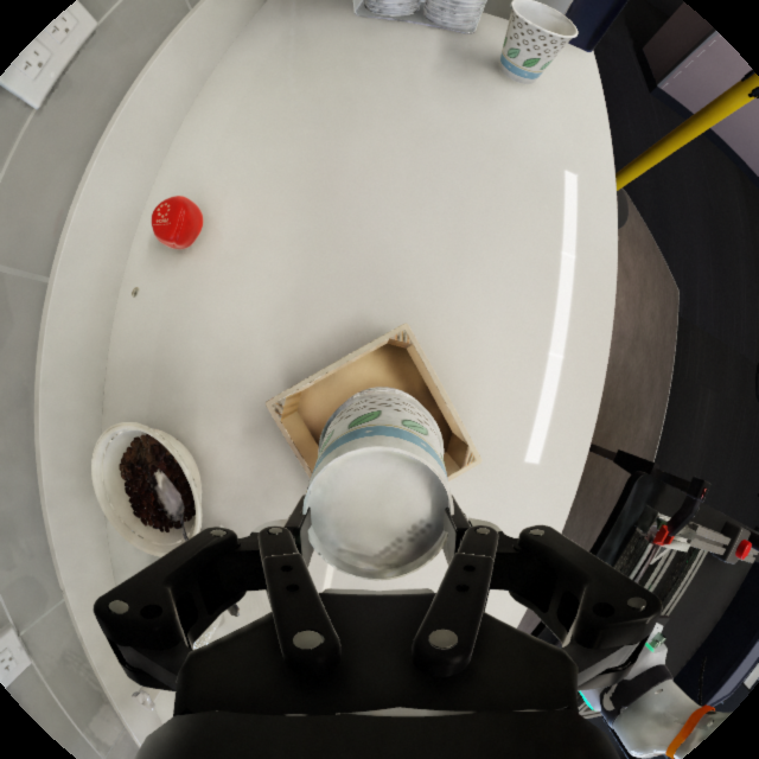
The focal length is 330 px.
Q1. am i left of the white bowl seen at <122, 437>
Write 1 for yes and 0 for no.
A1. 0

Q2. Say the move that gets the fingers lined up with the coffee beans seen at <136, 496>. Reply in plain English.
A2. Just 28.0 cm to the left and 7.8 cm down.

Q3. What depth would a depth sensor at the camera report for the white bowl? Reply in plain English.
A3. 29.3 cm or so.

Q4. How far forward, along the gripper's axis, is the coffee beans seen at <136, 496> from the tips of the jaws? Reply in plain English.
A4. It's 14.6 cm.

